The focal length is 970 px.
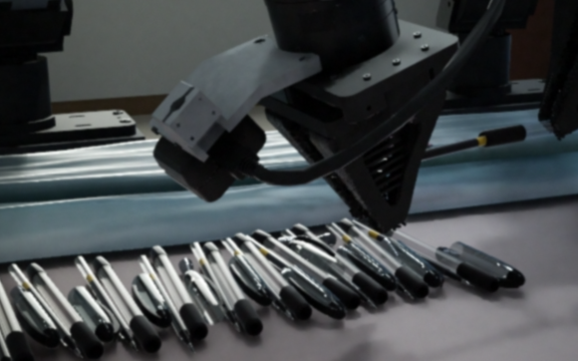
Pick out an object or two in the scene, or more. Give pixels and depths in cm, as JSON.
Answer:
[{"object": "clear pen barrel", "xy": [43, 280], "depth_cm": 53.7}, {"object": "pen cap", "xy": [318, 301], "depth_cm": 50.4}]

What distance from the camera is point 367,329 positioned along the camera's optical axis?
0.495 metres

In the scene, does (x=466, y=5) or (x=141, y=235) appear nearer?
(x=141, y=235)

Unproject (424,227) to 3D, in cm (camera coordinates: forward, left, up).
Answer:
(65.1, -9.1, -3.2)

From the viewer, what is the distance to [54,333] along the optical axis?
18.53 inches

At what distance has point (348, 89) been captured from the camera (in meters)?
0.409

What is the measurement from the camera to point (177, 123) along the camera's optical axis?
39.0 cm

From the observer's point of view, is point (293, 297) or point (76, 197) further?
point (76, 197)

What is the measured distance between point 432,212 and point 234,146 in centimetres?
29.4

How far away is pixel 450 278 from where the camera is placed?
561 millimetres

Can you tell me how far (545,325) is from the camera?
19.58 inches

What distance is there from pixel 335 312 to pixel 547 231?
21.0 centimetres

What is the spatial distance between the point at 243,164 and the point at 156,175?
0.230 m

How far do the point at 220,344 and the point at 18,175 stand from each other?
22.3cm

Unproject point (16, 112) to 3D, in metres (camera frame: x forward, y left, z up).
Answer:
(0.818, 0.229, 0.057)

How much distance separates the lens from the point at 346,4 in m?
0.416

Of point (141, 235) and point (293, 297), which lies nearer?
point (293, 297)

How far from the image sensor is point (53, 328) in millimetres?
475
